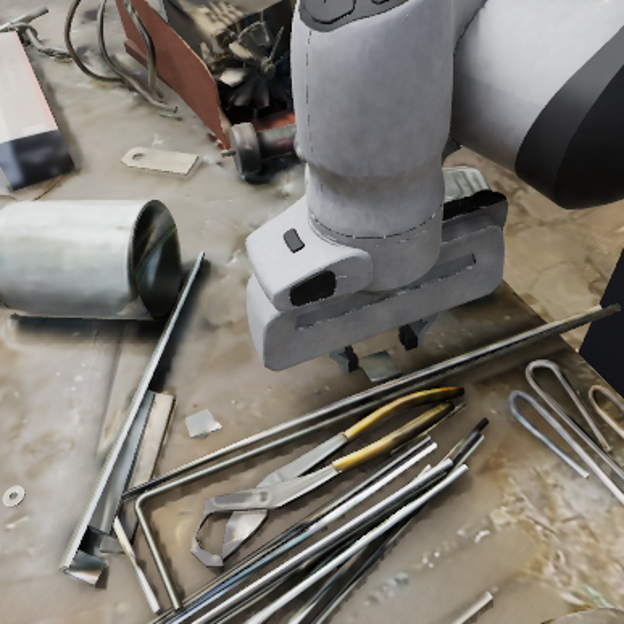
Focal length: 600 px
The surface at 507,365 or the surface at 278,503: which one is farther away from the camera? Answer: surface at 507,365
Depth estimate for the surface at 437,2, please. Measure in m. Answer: 0.295
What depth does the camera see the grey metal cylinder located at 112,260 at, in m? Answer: 0.511
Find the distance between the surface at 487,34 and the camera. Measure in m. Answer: 0.338
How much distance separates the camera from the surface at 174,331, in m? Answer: 0.578
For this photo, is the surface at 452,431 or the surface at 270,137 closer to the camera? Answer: surface at 452,431
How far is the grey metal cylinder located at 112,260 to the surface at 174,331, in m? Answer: 0.099
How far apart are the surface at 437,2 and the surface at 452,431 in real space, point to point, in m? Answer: 0.307
